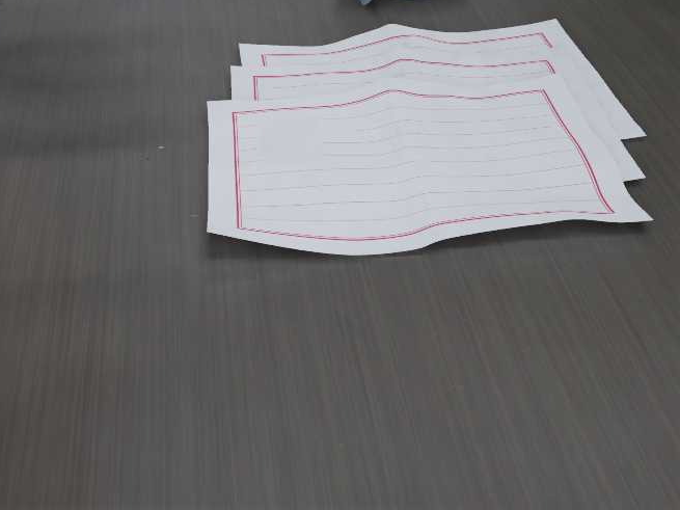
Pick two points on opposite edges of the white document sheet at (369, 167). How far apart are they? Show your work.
Real size ≈ 25.0 cm
Edges: (208, 188), (598, 139)
Size in the image = √((598 − 208)² + (188 − 139)²) = 393 px
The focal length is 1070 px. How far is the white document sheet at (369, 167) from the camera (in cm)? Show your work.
Distance from the camera = focal length × real size ÷ size in the image = 1070 × 25.0 ÷ 393 = 68.1 cm
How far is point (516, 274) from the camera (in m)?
0.587
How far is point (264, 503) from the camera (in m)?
0.463
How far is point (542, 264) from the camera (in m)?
0.594
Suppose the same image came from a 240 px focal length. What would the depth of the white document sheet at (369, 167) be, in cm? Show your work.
Distance from the camera = focal length × real size ÷ size in the image = 240 × 25.0 ÷ 393 = 15.3 cm
